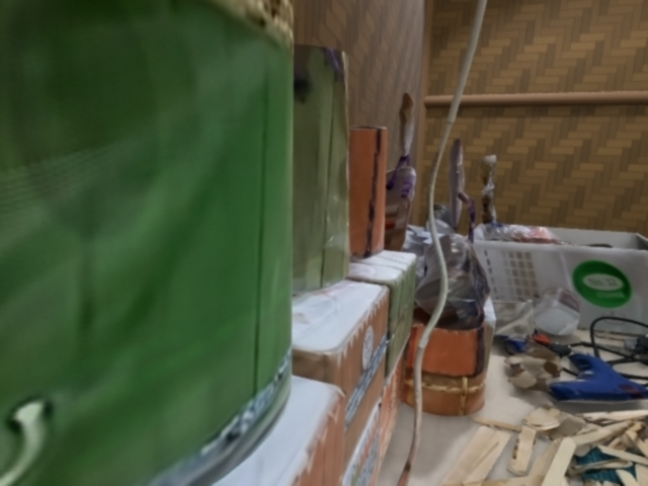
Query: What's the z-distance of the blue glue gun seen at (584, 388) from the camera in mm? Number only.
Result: 483
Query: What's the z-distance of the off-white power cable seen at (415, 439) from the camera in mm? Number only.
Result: 338
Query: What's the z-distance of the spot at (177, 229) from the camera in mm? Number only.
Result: 71
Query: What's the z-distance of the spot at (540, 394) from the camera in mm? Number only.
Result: 517
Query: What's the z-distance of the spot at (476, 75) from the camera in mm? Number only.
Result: 1580
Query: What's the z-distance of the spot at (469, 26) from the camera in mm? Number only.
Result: 1566
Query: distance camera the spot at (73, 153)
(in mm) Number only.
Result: 60
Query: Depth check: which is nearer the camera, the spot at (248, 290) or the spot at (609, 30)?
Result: spot at (248, 290)
